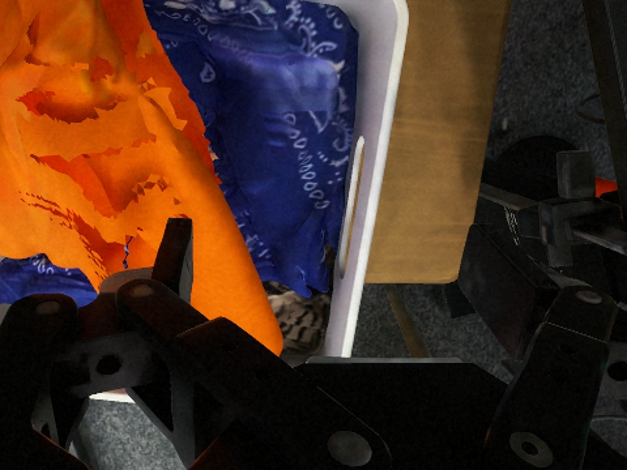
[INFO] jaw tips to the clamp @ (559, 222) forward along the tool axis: 19 centimeters
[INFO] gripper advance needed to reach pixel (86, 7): 8 centimeters
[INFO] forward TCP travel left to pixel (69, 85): 8 centimeters
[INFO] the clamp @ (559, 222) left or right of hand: right
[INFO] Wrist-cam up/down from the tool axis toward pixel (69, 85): up
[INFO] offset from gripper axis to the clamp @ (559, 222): right by 20 centimeters; down by 9 centimeters
